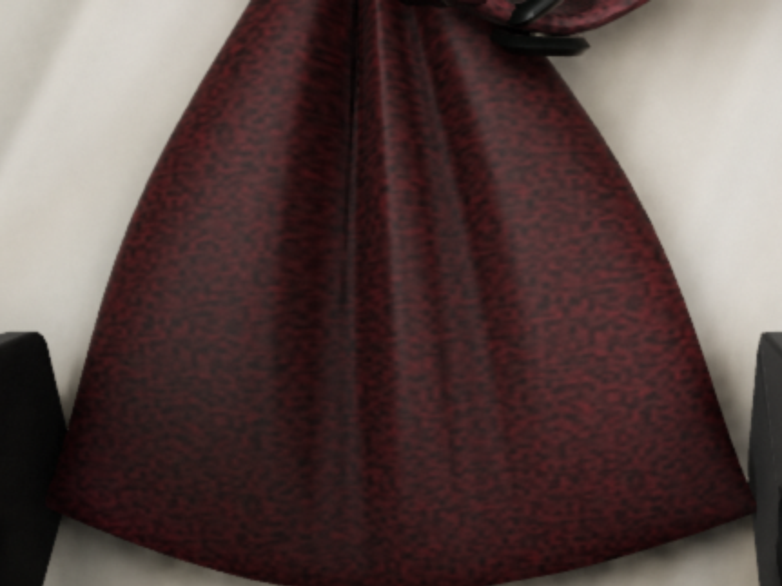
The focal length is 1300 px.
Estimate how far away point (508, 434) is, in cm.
10.5
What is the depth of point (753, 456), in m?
0.109
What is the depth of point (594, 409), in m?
0.103
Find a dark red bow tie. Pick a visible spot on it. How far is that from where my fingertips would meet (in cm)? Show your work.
Where the fingertips would meet: pixel (406, 398), depth ≈ 11.0 cm
Dark red bow tie: pixel (472, 412), depth ≈ 10.6 cm
Forward = object depth - fingertip depth = 10.6 - 11.0 = -0.4 cm
Right of the fingertips ≈ 0.6 cm
Down from the fingertips ≈ 0.1 cm
Total distance = √(forward² + right² + down²) = √((-0.4)² + 0.6² + 0.1²) = 0.7 cm
